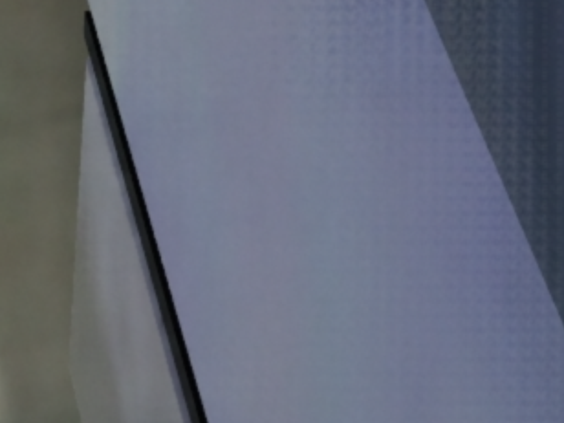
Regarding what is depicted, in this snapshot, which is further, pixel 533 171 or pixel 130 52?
pixel 130 52

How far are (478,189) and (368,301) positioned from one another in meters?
0.094

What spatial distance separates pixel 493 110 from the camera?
0.572m

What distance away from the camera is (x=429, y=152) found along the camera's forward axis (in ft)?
2.034

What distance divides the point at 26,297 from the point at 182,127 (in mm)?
506

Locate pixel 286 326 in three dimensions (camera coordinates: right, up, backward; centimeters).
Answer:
(0.1, -2.7, -76.0)

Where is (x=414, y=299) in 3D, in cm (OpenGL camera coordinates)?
(2.6, -1.7, -63.8)

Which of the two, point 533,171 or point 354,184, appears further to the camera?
point 354,184

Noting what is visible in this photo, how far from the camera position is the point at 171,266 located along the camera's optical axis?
35.72 inches

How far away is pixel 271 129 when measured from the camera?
0.761 m

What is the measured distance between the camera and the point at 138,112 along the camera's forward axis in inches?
37.20

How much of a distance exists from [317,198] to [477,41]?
14.4cm

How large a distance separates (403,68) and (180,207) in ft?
0.849

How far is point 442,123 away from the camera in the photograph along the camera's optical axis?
609 millimetres

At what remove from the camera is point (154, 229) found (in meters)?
0.930

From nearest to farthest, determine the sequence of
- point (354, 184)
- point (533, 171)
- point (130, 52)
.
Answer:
1. point (533, 171)
2. point (354, 184)
3. point (130, 52)

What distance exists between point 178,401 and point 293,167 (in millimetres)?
188

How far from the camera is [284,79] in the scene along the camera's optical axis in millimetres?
744

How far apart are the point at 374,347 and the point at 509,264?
108 mm

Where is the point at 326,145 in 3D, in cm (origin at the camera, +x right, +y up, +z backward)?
(1.0, 1.4, -70.5)

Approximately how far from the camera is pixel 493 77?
22.47 inches

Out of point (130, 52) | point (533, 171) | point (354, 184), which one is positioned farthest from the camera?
point (130, 52)
